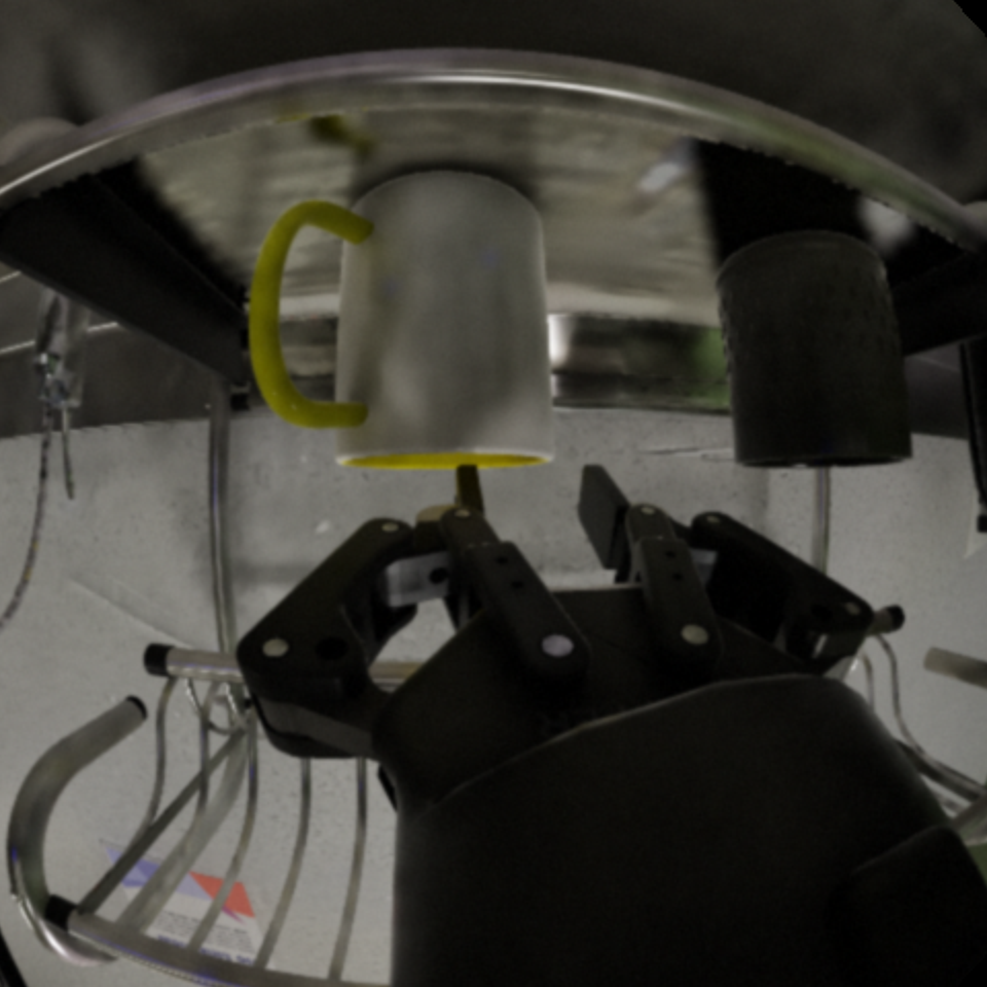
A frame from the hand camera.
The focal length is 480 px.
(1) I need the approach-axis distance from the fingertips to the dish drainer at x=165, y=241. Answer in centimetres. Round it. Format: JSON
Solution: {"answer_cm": 5}
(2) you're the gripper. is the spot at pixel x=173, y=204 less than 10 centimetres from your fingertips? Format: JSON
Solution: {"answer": false}
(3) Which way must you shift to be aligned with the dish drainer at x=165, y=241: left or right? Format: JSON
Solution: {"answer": "left"}
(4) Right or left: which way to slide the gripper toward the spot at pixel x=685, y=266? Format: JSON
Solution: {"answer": "right"}
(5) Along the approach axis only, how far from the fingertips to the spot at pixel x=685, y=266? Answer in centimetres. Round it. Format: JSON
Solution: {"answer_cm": 8}
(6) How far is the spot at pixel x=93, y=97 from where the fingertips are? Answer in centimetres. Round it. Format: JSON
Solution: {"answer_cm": 24}
